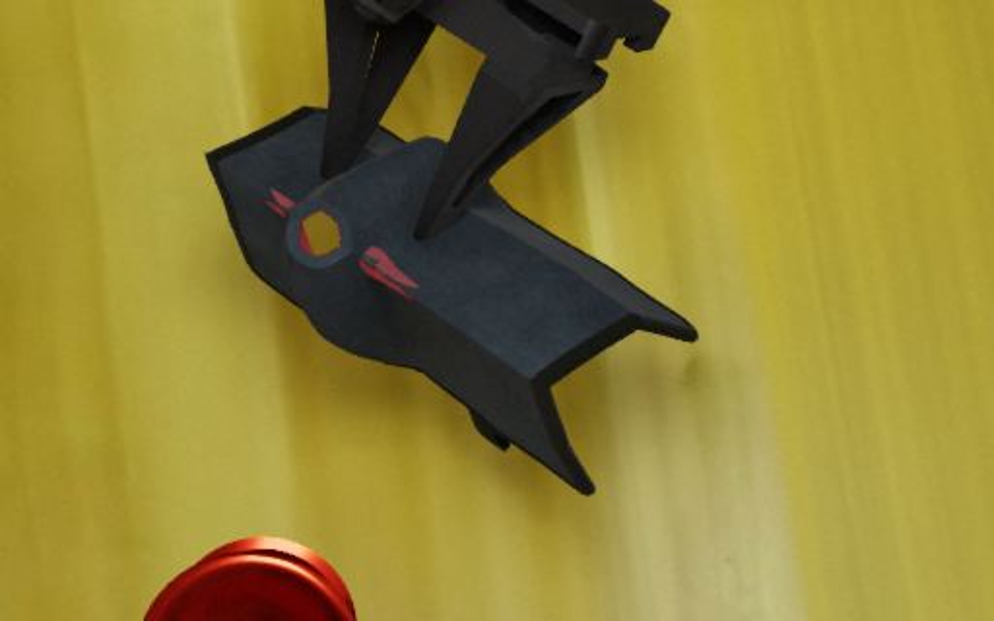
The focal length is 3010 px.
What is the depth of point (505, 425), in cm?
106.0
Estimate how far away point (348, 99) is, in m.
0.980
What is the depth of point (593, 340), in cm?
98.2
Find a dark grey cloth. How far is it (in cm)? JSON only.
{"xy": [490, 294], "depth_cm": 98.0}
